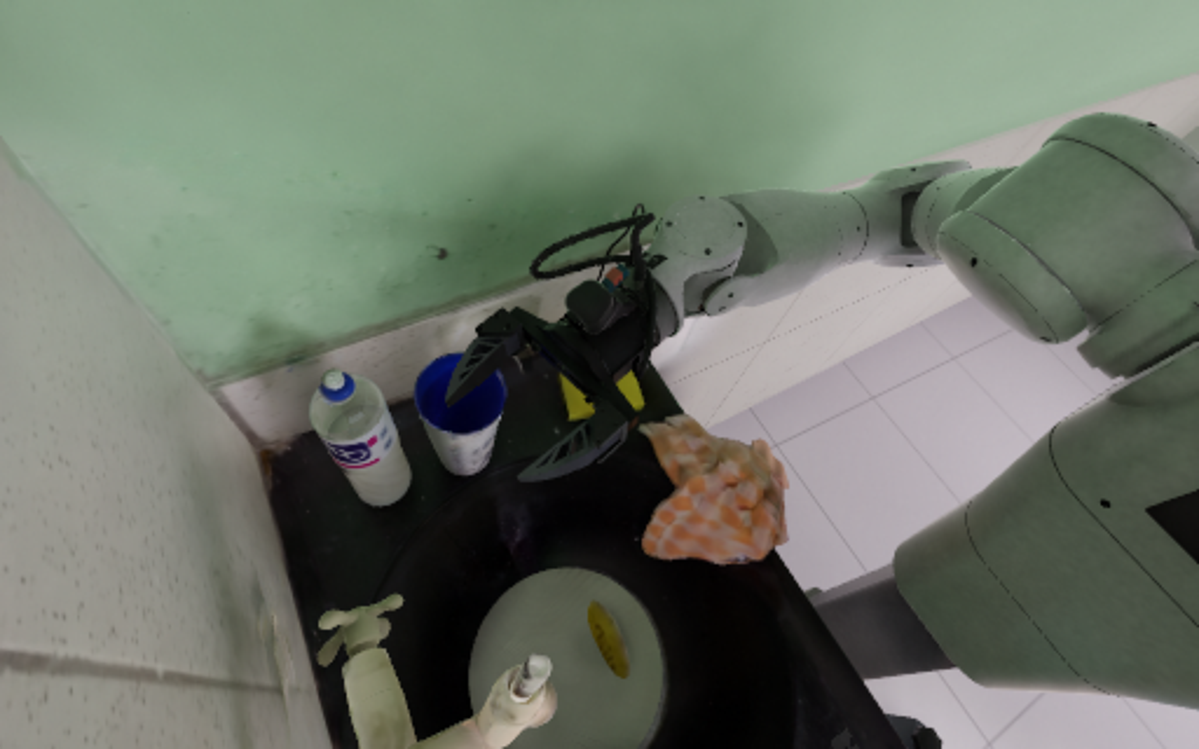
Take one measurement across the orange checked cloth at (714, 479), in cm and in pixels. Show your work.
Actual size ~ 16.1 cm
Endpoints: (714, 435), (714, 561)
Apparent size = 561 - 435 = 126 px
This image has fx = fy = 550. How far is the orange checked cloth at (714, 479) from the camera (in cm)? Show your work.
Depth = focal length * actual size / apparent size = 550 * 16.1 / 126 = 70.3 cm
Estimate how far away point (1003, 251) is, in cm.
35.2
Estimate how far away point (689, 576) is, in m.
0.757
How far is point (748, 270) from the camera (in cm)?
55.4
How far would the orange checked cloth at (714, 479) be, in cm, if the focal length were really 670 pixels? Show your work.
Depth = focal length * actual size / apparent size = 670 * 16.1 / 126 = 85.6 cm
